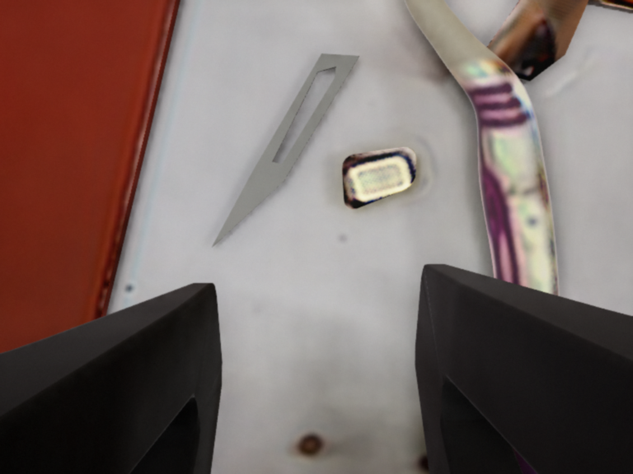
How far into the scene is the surface at <0, 271>, counting from the camera, in inches? A rough figure will do. Answer: 4 inches
How much distance lies between the surface at <527, 142> and the surface at <124, 25>, point to point, in inches? A rough figure will do. Answer: 3 inches
I'd like to know the distance between the small thin scalpel blade located at <268, 178> and the surface at <110, 212>. Report lengths in inches. A rough figure will do. Answer: 1 inch
Check whether the distance from the camera to the surface at <509, 227> is below 8 inches. True or false? Answer: True
At what distance from the camera does the surface at <527, 142> appear, in inches? A rough figure will do. Answer: 4 inches
